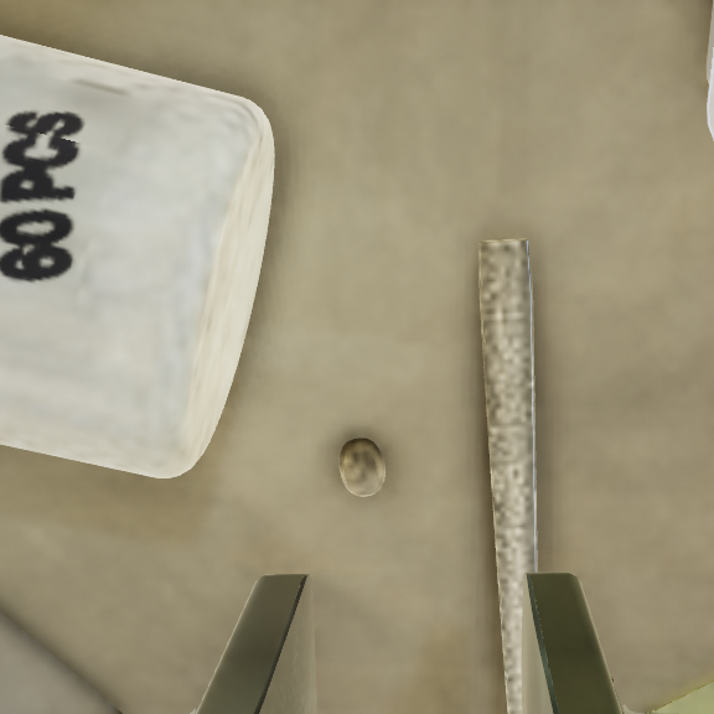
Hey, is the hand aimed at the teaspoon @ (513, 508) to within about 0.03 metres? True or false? True
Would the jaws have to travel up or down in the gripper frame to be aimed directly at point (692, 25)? Up
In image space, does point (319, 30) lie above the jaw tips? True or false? True
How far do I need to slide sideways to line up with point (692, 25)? 4.0 centimetres to the right
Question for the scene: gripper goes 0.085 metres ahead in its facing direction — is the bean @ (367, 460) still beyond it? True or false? False
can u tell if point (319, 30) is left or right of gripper Left
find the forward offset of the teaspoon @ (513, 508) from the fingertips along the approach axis 4.3 centimetres
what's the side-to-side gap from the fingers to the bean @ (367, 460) 1.1 centimetres to the left
